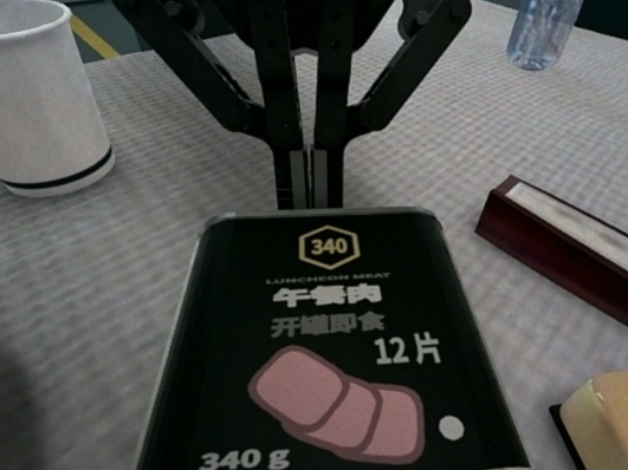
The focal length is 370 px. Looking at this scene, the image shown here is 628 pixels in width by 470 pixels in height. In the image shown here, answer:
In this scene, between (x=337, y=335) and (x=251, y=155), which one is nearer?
(x=337, y=335)

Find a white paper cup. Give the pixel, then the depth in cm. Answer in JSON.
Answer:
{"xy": [37, 136], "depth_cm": 20.5}

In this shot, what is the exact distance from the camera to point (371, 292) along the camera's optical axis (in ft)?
0.381

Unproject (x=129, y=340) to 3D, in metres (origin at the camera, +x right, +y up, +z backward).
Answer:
(-0.073, -0.043, -0.166)

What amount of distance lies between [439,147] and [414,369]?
20.6cm

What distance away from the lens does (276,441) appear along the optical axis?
0.293 feet

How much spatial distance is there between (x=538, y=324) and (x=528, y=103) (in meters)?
0.247

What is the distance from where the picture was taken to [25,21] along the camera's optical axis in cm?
22.1

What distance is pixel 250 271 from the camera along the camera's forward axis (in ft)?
0.409

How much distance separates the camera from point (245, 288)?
0.393ft

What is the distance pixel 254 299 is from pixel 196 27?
101mm

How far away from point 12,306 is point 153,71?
0.834 ft

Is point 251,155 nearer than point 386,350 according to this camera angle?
No

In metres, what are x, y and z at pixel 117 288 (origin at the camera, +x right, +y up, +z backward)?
(-0.087, -0.024, -0.184)

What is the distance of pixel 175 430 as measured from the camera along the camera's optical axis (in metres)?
0.093

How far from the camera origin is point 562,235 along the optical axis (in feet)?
0.516

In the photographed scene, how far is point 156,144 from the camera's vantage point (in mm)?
270

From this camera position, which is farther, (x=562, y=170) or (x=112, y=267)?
(x=562, y=170)
